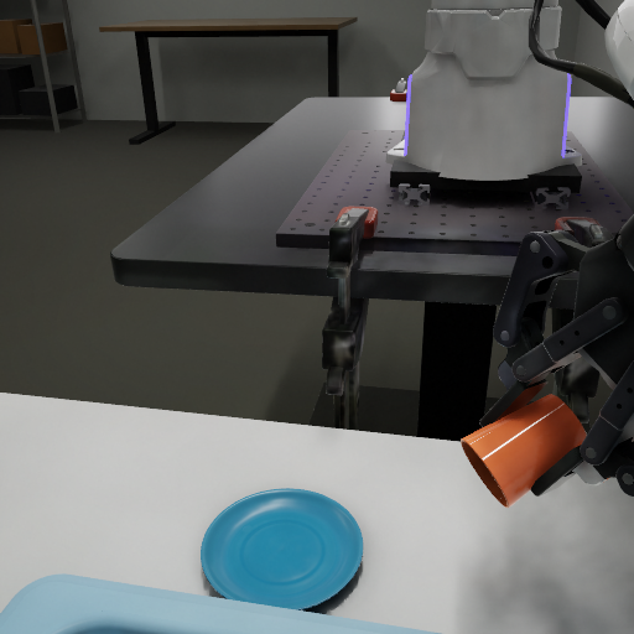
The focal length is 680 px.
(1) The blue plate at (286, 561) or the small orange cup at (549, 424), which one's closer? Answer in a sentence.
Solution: The small orange cup is closer.
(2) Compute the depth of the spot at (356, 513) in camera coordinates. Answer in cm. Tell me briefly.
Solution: Around 45.1 cm.
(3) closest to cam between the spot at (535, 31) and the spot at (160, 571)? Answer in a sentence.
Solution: The spot at (535, 31) is the nearer one.
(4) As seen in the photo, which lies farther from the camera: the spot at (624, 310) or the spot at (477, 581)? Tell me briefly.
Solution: Looks like the spot at (477, 581).
